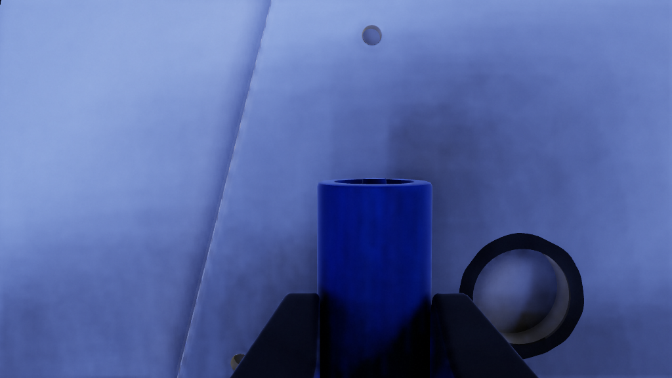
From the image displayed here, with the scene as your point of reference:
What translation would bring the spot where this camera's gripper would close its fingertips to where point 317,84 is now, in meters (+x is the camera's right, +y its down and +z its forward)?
(-0.007, -0.035, 0.033)

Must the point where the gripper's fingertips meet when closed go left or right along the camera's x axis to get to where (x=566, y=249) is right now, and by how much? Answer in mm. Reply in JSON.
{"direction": "right", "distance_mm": 37}

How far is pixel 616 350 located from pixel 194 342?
74mm

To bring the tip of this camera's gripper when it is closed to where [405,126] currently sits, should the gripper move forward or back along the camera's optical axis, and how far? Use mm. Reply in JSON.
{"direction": "forward", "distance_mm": 33}

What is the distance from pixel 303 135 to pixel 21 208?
0.055 m

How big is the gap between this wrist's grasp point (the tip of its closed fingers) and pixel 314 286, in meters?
0.036

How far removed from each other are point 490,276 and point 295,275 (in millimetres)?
37

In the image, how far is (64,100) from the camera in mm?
138

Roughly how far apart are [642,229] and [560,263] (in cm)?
1.5

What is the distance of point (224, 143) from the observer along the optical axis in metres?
0.138

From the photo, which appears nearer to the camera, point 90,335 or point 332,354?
point 332,354

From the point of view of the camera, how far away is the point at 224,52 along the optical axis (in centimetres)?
13.7

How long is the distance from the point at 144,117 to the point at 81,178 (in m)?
0.016

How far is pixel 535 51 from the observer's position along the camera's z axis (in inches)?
5.06

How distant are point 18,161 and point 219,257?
4.3 cm

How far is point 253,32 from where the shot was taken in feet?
0.449

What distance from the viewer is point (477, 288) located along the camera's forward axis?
14.0cm

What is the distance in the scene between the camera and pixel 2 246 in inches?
5.51

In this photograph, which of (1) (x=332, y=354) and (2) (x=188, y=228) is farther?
(2) (x=188, y=228)

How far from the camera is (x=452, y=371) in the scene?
3.07 inches

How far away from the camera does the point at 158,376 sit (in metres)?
0.142

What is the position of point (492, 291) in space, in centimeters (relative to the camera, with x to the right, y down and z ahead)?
(2.9, 1.9, 14.0)

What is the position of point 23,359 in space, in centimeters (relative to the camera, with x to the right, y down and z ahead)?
(-5.9, 3.2, 14.1)

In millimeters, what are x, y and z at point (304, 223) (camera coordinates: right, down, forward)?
(-5, 6, 131)
